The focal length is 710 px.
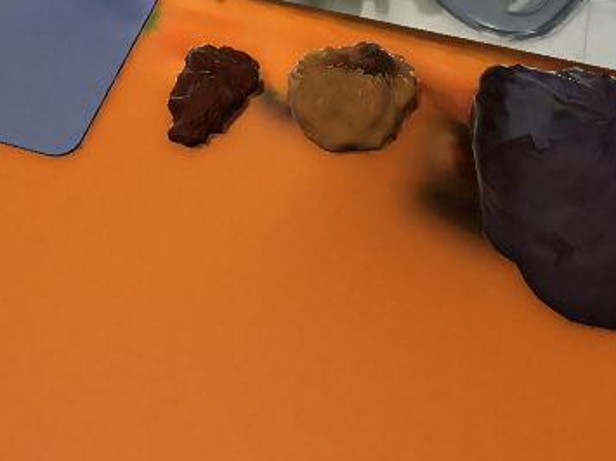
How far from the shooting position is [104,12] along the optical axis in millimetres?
594

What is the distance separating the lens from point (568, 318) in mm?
437

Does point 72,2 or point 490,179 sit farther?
point 72,2

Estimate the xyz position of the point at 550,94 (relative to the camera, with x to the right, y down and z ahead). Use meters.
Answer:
(0.166, -0.093, 0.473)

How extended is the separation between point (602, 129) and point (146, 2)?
0.385 metres

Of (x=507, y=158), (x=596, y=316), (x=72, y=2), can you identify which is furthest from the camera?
(x=72, y=2)

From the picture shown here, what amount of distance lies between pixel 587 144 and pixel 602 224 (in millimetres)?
56

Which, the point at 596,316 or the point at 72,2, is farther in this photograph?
the point at 72,2

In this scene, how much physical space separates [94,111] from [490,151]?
29.3 centimetres

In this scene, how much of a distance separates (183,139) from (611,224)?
29.3cm

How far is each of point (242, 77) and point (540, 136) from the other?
0.223m

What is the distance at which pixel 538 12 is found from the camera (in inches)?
62.62

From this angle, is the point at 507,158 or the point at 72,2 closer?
the point at 507,158

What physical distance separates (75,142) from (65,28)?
5.01 inches

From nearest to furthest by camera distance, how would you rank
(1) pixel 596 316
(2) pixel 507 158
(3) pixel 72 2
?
(1) pixel 596 316 → (2) pixel 507 158 → (3) pixel 72 2

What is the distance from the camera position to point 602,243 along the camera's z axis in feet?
1.396

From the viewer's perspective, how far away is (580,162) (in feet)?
1.463

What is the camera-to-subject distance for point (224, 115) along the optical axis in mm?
519

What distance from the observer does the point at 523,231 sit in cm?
44.6

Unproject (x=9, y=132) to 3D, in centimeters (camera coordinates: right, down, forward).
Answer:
(-21.9, -7.3, 52.6)

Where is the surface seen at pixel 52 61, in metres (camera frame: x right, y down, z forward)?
(-0.204, -0.136, 0.564)

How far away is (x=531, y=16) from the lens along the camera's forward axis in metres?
1.586

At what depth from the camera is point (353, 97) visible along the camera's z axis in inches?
19.89
